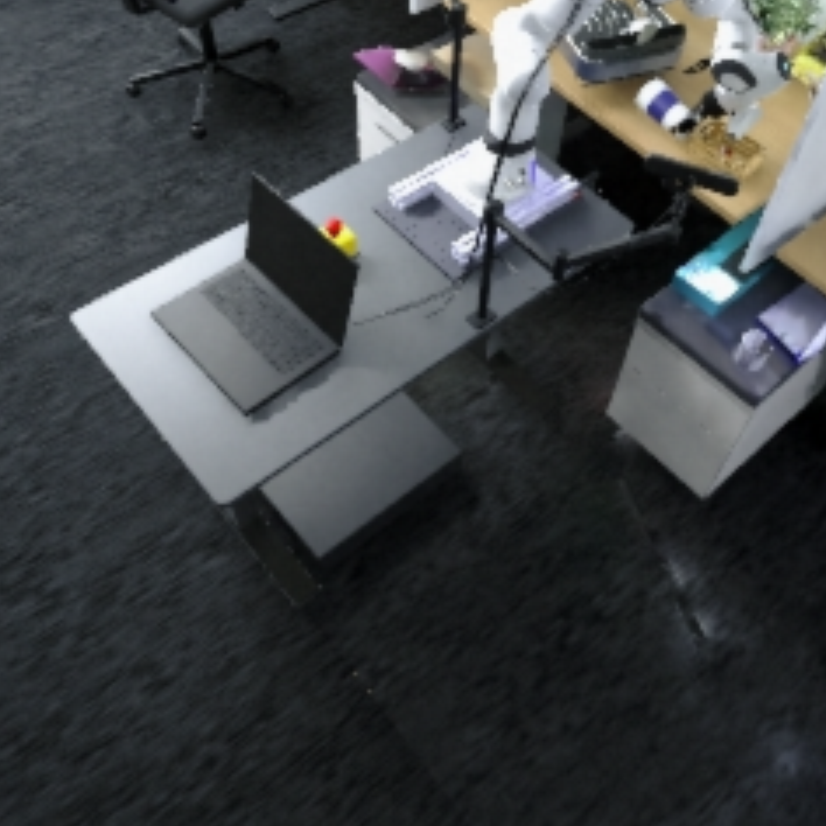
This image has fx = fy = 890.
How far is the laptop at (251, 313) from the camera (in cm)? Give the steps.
Real span ≈ 39.3 cm
Edge pixels: (202, 370), (325, 231)
Span in the image = sqrt((325 - 202)^2 + (370 - 231)^2) = 186 px
Distance from the camera = focal length * real span / span in the image = 890 * 39.3 / 186 = 188.0 cm
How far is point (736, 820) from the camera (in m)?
2.08
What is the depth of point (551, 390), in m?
2.77
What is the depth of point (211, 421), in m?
1.81
